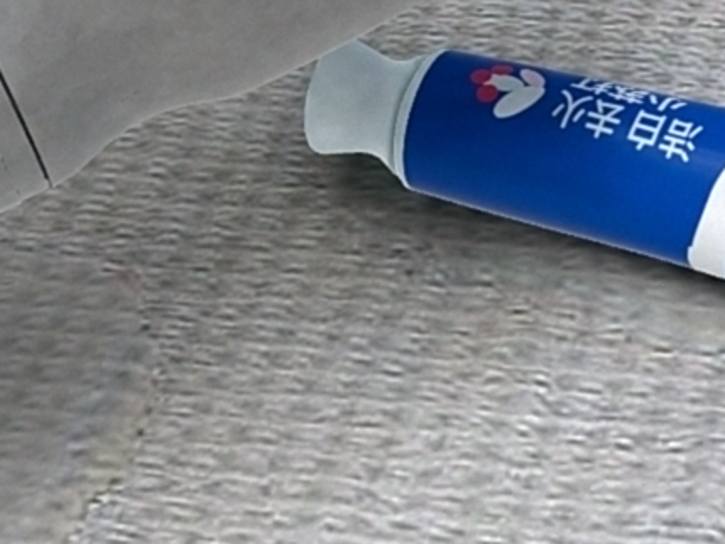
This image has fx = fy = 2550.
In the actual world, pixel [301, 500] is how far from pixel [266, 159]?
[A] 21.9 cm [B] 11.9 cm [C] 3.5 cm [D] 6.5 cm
[B]
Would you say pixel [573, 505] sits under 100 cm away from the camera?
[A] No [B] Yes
[B]
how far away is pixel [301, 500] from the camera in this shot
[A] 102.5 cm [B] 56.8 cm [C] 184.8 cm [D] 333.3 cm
[B]
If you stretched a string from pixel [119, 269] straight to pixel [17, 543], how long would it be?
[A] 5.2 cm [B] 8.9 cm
[B]
